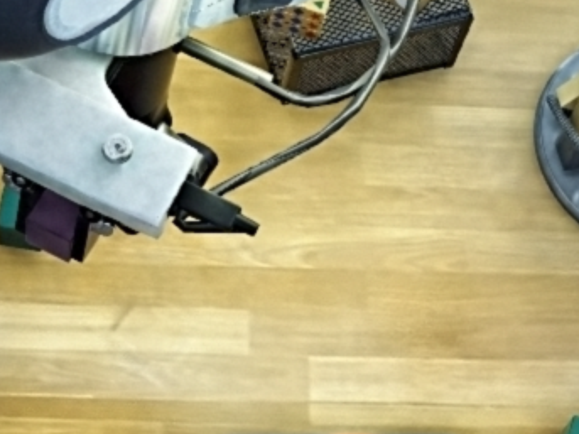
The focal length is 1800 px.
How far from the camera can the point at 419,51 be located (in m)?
1.069

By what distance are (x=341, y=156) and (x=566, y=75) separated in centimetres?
14.9

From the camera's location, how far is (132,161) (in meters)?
0.715

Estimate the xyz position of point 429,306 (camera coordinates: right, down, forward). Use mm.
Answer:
(80, 51, 1031)

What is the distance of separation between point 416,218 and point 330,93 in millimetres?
286

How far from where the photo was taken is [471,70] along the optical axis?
3.615 ft

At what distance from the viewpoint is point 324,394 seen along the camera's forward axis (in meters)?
1.000

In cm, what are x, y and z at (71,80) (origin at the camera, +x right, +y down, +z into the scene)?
(-8.9, -5.6, 73.2)

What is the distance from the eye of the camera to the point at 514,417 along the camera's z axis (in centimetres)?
100.9

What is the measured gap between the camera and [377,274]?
40.76 inches

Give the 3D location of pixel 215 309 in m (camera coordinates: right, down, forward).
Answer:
(-0.042, 0.052, 1.013)

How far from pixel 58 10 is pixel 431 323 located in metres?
0.452

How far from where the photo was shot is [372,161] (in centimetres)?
106.6

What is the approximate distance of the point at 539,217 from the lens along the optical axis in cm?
106.5

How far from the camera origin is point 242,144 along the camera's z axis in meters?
1.060
